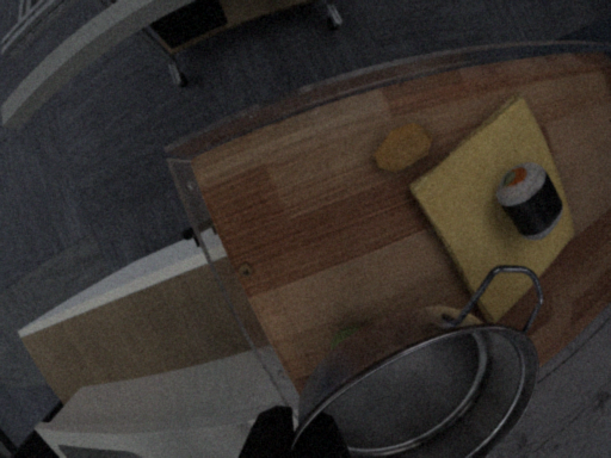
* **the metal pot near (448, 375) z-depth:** 101 millimetres
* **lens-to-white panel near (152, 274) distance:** 263 millimetres
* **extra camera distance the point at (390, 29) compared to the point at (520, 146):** 530 millimetres
